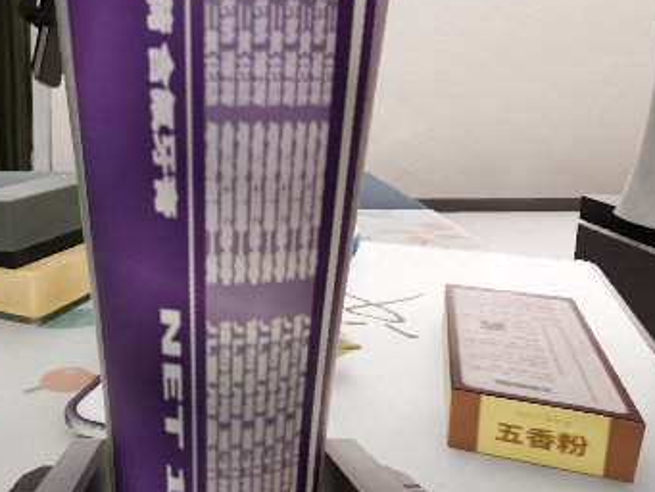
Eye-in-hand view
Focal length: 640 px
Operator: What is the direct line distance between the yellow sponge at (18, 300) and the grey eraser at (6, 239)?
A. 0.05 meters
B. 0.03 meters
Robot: B
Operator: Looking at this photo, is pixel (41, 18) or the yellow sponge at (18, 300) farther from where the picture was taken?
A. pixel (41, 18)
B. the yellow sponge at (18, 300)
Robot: A
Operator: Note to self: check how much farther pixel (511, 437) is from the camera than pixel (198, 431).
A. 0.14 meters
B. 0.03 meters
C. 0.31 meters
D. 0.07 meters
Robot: A
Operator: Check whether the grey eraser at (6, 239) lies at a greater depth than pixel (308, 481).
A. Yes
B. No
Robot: A
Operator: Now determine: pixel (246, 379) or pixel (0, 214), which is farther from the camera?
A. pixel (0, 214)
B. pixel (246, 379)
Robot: A
